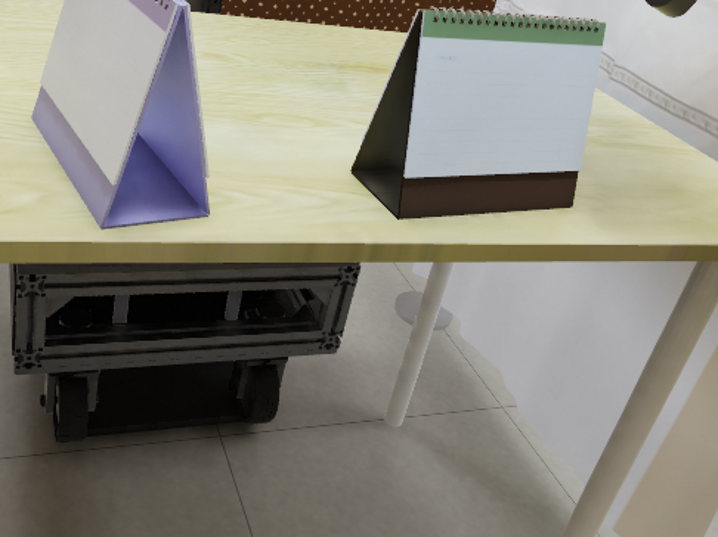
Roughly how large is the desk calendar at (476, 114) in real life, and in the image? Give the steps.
Real size: about 17.1 cm
Edges: (469, 215), (484, 10)
Size in pixels = sqrt((484 - 469)^2 + (215 - 10)^2) = 206 px
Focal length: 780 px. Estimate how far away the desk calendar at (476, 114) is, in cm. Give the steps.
Depth = focal length * real size / size in pixels = 780 * 17.1 / 206 = 64.7 cm
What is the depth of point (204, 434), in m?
1.397
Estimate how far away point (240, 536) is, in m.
1.221
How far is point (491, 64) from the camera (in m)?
0.636
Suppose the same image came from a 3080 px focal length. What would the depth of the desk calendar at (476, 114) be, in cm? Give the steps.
Depth = focal length * real size / size in pixels = 3080 * 17.1 / 206 = 255.7 cm
